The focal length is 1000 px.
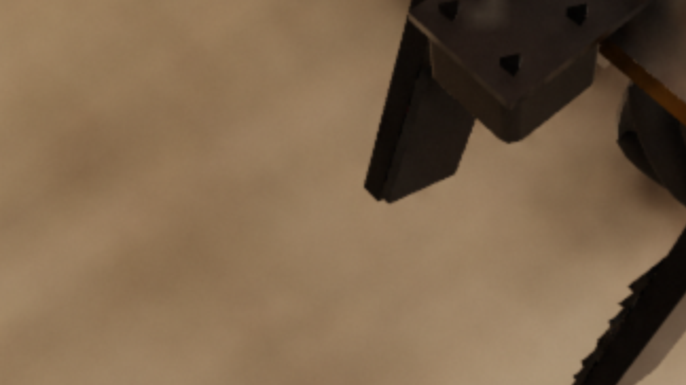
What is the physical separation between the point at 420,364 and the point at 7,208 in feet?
1.19

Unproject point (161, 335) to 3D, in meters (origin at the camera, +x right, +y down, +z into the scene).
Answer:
(-0.135, 0.109, 0.770)

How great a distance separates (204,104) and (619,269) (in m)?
0.38

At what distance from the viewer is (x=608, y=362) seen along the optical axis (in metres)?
0.23

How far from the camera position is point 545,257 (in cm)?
75.6

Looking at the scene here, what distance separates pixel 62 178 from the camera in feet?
2.81

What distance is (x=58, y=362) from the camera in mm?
771

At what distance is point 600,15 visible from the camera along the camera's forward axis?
177mm

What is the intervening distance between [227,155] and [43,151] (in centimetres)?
15.4

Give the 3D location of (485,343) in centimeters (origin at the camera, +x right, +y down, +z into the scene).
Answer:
(10.6, 11.2, 72.6)

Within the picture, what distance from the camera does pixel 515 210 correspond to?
0.78 meters

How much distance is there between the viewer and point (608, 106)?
81.9 centimetres

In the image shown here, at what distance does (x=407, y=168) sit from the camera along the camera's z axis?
10.74 inches

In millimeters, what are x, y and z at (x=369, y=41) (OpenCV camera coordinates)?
(25, -130, 888)

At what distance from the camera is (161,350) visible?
76.3 cm
